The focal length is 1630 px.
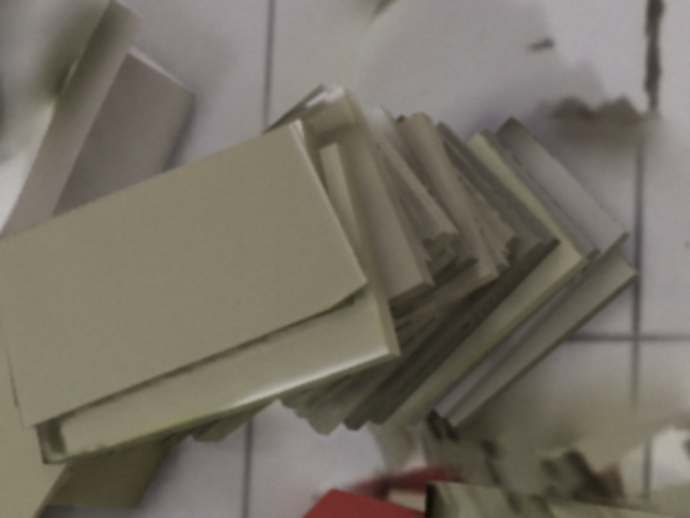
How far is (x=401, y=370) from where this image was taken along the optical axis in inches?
43.34

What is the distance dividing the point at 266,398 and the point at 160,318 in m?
0.07

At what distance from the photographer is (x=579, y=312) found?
114.0cm

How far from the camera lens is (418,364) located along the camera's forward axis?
1.10 metres

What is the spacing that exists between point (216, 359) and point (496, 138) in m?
0.34

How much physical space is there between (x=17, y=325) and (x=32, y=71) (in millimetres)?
214

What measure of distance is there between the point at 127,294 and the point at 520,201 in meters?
0.32

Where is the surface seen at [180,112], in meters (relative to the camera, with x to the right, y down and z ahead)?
(-0.132, -0.118, 1.305)

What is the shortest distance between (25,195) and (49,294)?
0.528ft

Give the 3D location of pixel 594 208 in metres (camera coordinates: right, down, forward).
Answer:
(0.170, -0.034, 1.130)

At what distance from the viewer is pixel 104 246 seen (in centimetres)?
91.6

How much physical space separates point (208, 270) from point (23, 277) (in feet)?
0.41

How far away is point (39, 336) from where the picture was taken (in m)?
0.93

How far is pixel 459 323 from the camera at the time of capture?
109.5 centimetres

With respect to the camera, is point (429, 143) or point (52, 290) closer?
point (52, 290)

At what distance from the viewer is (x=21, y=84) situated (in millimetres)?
1074

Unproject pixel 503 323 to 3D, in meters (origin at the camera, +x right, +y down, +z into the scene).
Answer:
(0.107, 0.044, 1.110)

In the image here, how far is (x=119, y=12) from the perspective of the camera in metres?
1.06

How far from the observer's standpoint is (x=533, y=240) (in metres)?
1.07

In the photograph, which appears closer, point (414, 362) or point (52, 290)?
point (52, 290)
